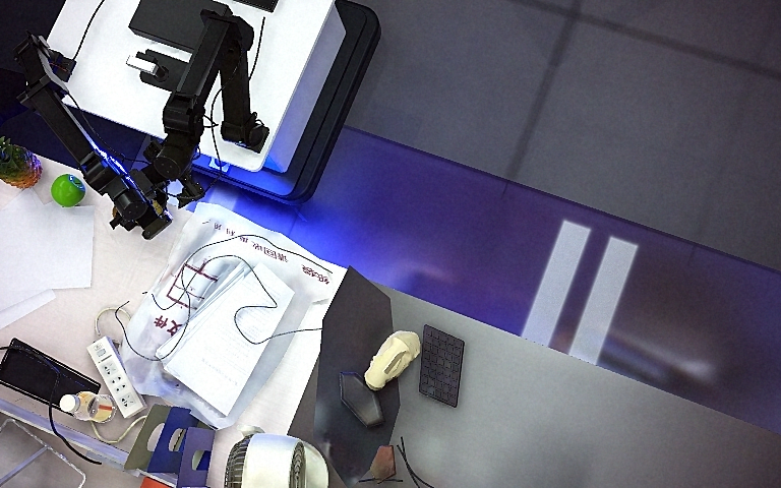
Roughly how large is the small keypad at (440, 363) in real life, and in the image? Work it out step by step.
Physical size ≈ 15.3 cm
Edges: (436, 399), (444, 332)
Apparent size = sqrt((444 - 436)^2 + (399 - 332)^2) = 67 px
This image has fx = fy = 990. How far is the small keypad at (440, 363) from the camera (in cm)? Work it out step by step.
Depth = focal length * physical size / apparent size = 990 * 15.3 / 67 = 226.1 cm
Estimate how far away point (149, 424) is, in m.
2.125
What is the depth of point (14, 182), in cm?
244.1
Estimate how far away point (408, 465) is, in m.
2.225
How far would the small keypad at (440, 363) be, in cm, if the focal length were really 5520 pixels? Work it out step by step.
Depth = focal length * physical size / apparent size = 5520 * 15.3 / 67 = 1260.5 cm
